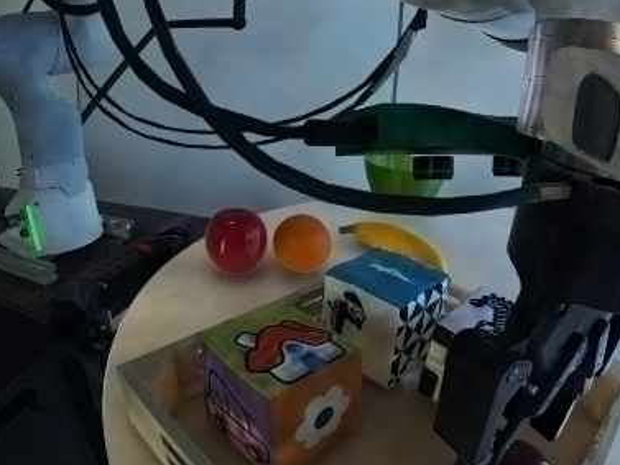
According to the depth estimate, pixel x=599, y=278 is 136mm from the camera.
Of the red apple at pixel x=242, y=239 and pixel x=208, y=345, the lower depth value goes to pixel x=208, y=345.
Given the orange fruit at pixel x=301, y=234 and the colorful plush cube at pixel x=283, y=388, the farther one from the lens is the orange fruit.
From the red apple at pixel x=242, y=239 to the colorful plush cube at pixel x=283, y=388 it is 285mm.
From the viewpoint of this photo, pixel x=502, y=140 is 177mm away.
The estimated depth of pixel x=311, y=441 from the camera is 255mm.
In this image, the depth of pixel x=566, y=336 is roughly 162mm.
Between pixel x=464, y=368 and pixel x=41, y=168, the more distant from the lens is pixel x=41, y=168.
